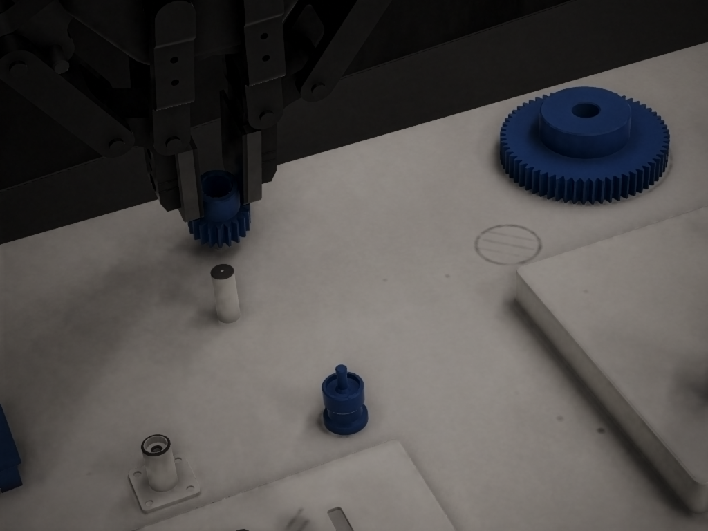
Q: State how much farther from the camera the point at x=478, y=34 is than the small blue connector @ x=342, y=400. In metres, please.
A: 0.206 m.
Q: State how much farther from the camera the point at x=588, y=125 is than the point at x=536, y=415. In metres, please.
A: 0.085 m.
Q: what is distance of the point at x=197, y=221 to the camera
In metres, please.
A: 0.478 m.
Q: What is the distance between the camera and the point at x=357, y=30? In metres, please.
A: 0.433 m.
